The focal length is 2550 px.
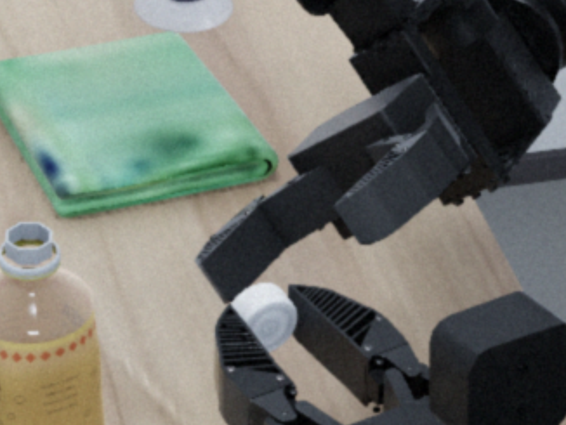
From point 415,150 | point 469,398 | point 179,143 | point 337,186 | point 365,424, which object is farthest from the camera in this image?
point 179,143

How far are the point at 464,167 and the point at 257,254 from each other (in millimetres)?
115

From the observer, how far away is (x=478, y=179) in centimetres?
135.6

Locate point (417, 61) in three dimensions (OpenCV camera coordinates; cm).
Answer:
(7.0, -7.9, 133.6)

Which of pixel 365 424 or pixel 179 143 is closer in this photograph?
pixel 365 424

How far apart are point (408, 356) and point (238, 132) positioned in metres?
0.59

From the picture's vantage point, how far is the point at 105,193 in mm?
1640

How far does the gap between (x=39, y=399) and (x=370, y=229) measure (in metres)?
0.23

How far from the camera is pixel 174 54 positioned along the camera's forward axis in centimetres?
175.6

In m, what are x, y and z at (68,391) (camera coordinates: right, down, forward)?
(-0.113, 0.094, 1.344)

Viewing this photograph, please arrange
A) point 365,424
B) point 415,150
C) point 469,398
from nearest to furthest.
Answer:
point 469,398 → point 365,424 → point 415,150

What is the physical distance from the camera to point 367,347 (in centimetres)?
111.0

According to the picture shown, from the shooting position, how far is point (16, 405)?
133.7 centimetres

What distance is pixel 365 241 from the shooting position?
1219 millimetres

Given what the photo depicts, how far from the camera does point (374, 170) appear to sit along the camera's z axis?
1233mm

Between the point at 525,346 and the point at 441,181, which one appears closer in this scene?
the point at 525,346

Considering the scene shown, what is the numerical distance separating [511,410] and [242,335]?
7.48 inches

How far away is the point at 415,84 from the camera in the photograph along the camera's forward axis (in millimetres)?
1301

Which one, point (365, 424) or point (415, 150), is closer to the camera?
point (365, 424)

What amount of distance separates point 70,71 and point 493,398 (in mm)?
831

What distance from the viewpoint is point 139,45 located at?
5.787 feet

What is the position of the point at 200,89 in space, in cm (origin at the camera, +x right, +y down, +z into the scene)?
(-5.6, -8.3, 172.2)

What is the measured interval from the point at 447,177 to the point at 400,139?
0.119 feet
